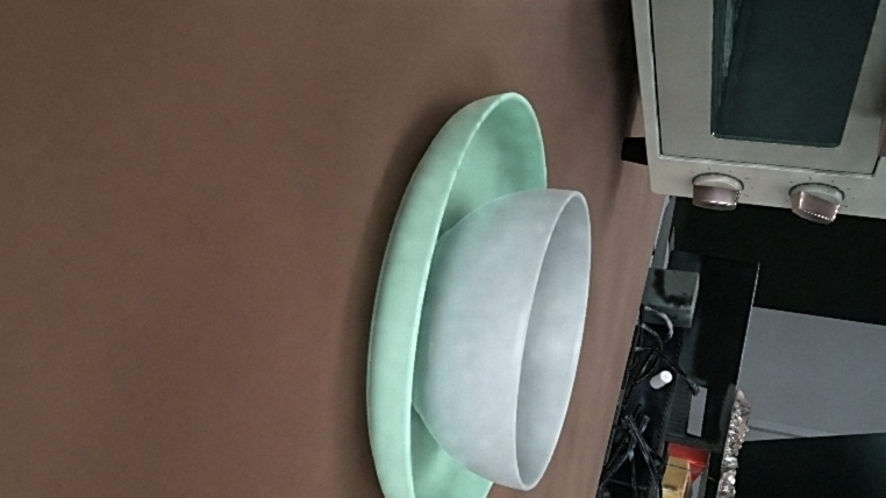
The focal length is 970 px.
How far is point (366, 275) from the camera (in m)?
0.325
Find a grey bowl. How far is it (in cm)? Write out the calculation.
Position in the image: (502, 398)
Edge pixels: (476, 474), (524, 190)
Apparent span = sqrt((524 - 476)^2 + (474 - 190)^2) = 288 px
Physical span ≈ 10.6 cm
Distance = focal length * physical span / apparent span = 970 * 10.6 / 288 = 35.7 cm
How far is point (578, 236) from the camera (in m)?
0.412
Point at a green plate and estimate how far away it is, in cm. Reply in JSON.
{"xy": [484, 154], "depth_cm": 41.3}
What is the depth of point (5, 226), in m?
0.169
